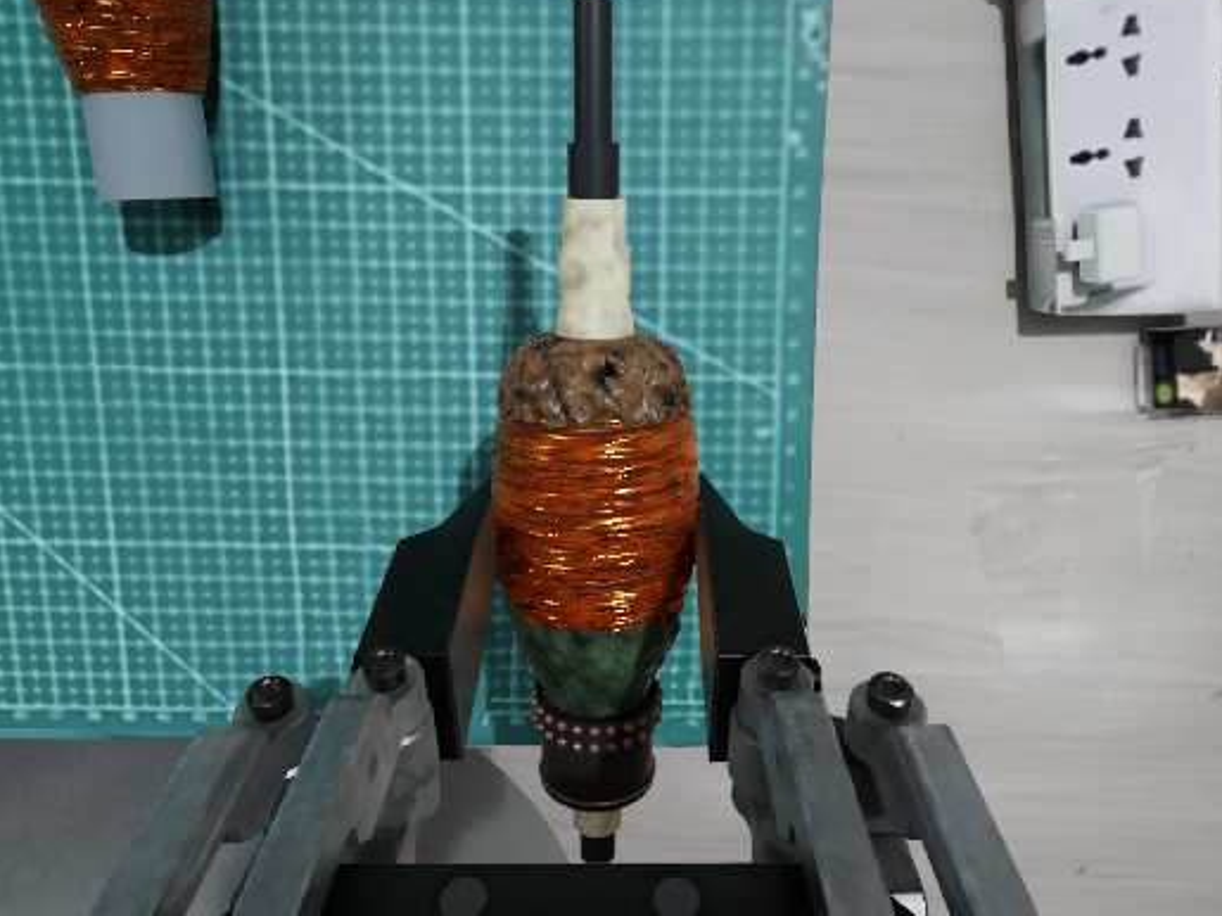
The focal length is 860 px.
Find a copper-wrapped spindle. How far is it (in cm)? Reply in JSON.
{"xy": [558, 442], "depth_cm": 14.0}
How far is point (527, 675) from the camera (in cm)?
24.5
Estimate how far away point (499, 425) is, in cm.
15.0
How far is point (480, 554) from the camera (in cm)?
14.0
